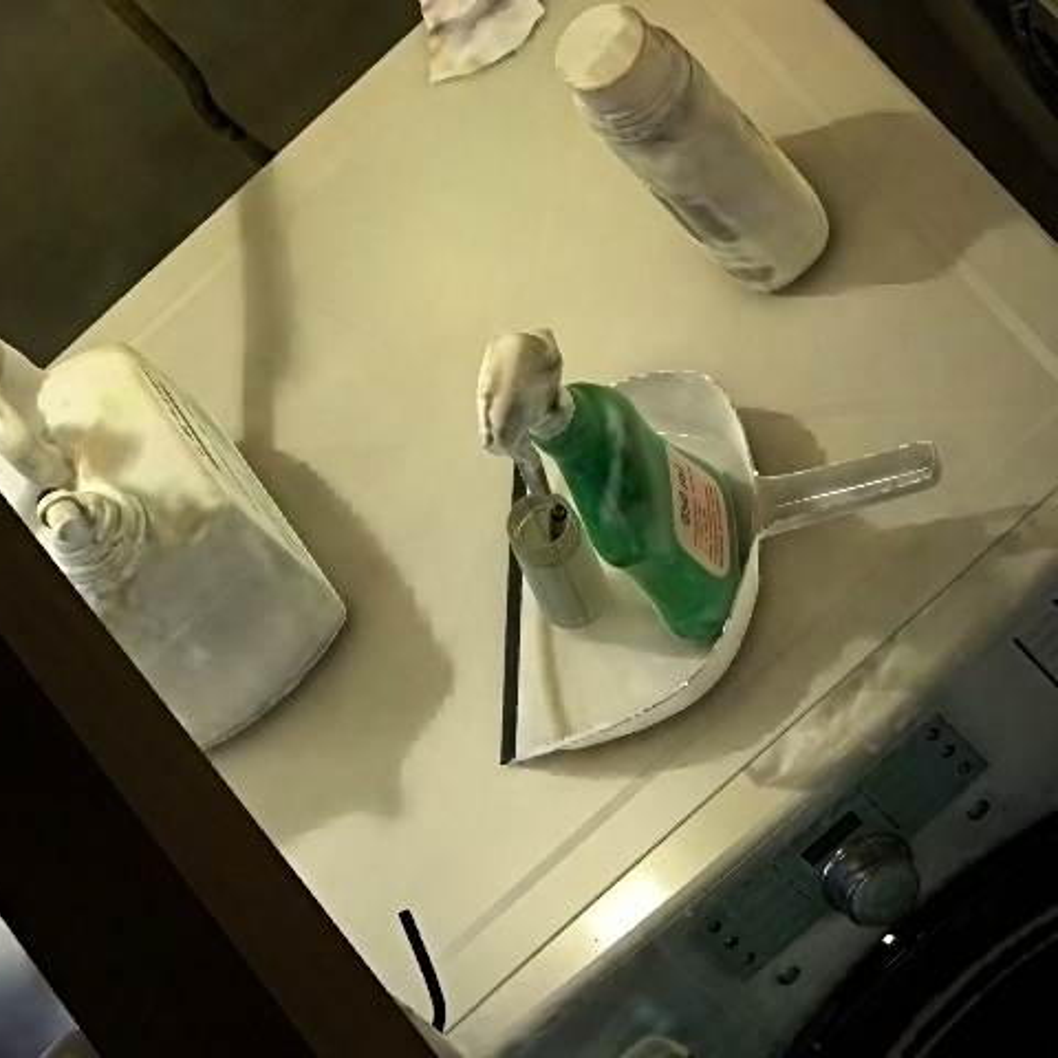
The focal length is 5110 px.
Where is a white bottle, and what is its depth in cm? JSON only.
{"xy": [741, 184], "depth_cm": 314.1}
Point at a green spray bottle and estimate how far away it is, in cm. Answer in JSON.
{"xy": [629, 505], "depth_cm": 304.7}
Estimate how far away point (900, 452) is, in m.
3.045
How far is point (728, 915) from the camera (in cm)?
307.7
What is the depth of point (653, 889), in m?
3.077
